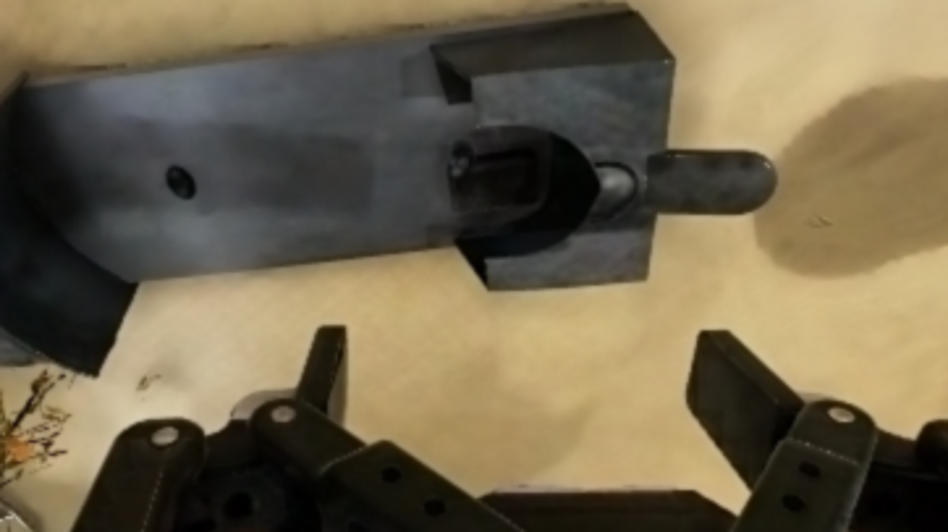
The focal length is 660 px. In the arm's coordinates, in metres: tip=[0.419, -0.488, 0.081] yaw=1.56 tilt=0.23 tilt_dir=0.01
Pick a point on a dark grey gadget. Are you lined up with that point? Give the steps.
Dark grey gadget: at (113, 169)
Where the gripper would land: (476, 146)
Offset right in the image ≈ -0.150 m
Offset up in the image ≈ -0.015 m
Image right, in the arm's axes = (cos(yaw), sin(yaw)) = (cos(1.56), sin(1.56)) = (0.011, 1.000)
Image up, in the arm's axes = (-sin(yaw), cos(yaw)) = (-1.000, 0.011)
Move = offset right × image right + offset up × image up = -0.150 × (0.011, 1.000) + (-0.015) × (-1.000, 0.011) = (0.013, -0.150) m
New position = tip + move = (0.419, -0.488) + (0.013, -0.150) = (0.432, -0.638) m
Distance to move = √(0.013² + (-0.150)²) = 0.151 m
Lined up (within 0.02 m)? 0.151 ≥ 0.02, so no
